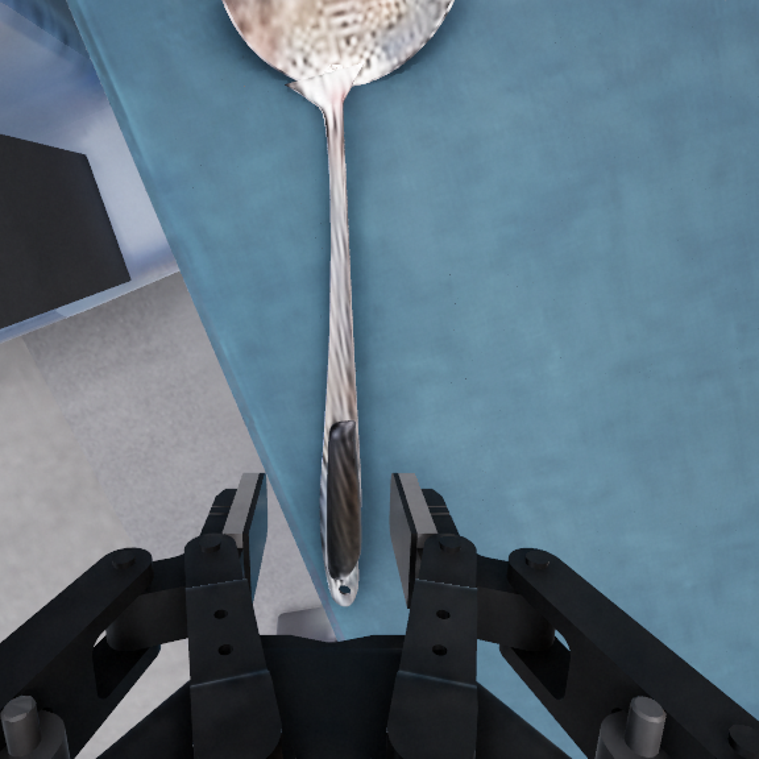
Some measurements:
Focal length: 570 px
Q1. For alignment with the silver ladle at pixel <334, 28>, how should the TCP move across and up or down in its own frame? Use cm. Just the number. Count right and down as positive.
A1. (+0.2, -14.7)

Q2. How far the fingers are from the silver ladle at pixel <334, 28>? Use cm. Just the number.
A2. 16.3

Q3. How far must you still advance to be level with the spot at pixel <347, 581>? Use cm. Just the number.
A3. 6.5

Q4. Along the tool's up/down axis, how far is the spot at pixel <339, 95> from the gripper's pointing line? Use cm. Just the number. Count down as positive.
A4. -12.6

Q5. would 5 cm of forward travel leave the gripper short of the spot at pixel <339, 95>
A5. Yes.

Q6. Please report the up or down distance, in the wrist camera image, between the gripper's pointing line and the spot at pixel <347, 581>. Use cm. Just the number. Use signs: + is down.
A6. +7.3

